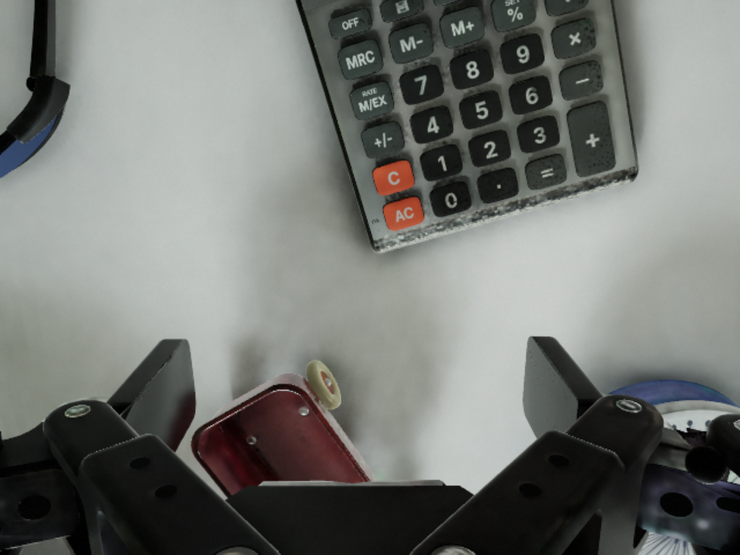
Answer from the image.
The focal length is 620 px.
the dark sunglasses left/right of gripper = left
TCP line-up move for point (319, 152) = 1 inch to the left, 2 inches up
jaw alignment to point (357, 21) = 0 inches to the left, 4 inches up
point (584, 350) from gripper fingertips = 5 inches
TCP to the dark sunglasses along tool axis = 2 inches
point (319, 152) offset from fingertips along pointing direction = 3 inches
